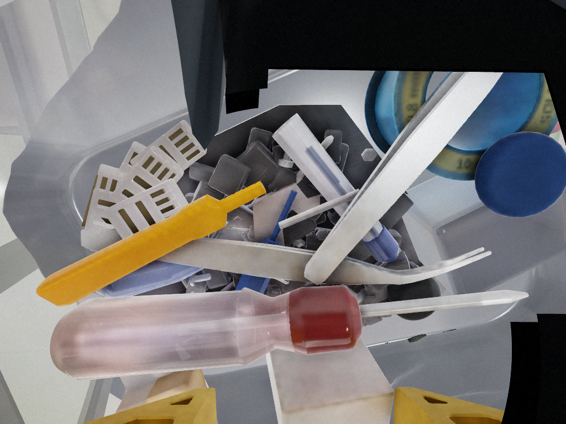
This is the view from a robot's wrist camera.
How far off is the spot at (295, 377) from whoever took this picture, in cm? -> 9.3
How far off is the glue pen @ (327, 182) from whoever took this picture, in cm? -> 8.1
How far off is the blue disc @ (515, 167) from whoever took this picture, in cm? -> 6.9
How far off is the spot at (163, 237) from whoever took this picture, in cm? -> 7.7
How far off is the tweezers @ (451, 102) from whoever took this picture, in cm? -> 6.2
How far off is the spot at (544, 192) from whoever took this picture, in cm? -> 7.0
